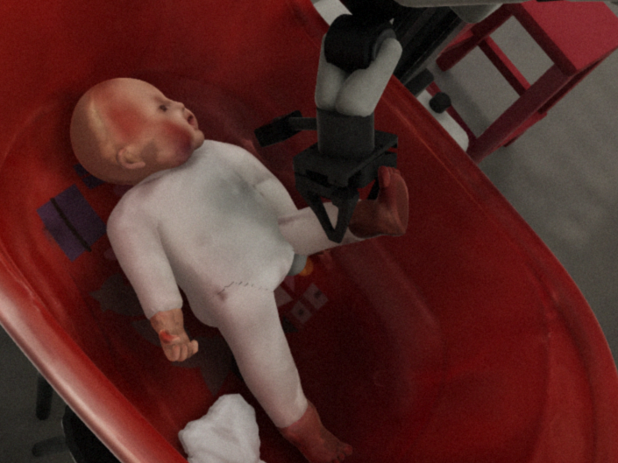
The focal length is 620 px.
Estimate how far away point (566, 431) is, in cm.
58.5
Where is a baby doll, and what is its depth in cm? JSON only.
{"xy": [232, 240], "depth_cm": 65.5}
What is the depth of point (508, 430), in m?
0.61
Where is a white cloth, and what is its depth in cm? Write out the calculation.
Position in the image: (223, 441)
Edge pixels: (187, 458), (260, 440)
Size in the image = √((260 - 187)² + (458 - 440)²) = 75 px
True size ≈ 7.7 cm
Depth = focal length · true size / size in the image = 620 · 7.7 / 75 = 63.7 cm
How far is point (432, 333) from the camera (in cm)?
75.7
